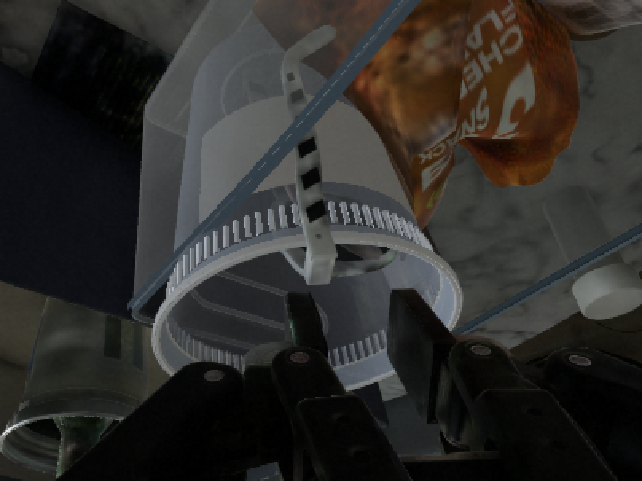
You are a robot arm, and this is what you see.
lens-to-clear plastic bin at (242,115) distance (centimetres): 20.7
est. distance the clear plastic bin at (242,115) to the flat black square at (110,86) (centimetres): 12.6
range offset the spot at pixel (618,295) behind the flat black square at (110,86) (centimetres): 6.7
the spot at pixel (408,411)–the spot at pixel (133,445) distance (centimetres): 65.9
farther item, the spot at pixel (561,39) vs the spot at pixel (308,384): spot at pixel (561,39)
